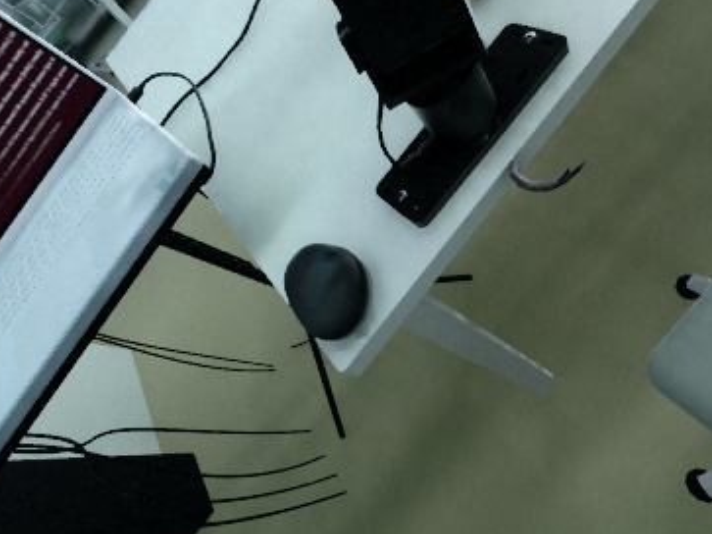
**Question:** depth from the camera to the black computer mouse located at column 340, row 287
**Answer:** 343 millimetres

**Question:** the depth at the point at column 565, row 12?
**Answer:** 330 millimetres

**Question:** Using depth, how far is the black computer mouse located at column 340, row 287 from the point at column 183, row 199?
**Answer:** 178 millimetres

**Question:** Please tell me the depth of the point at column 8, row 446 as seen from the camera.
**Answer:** 433 millimetres

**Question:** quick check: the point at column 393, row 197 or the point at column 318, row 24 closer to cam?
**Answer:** the point at column 393, row 197

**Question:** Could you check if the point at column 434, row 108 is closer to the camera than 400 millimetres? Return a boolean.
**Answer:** true

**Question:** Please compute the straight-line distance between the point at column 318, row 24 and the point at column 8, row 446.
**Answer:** 578 millimetres

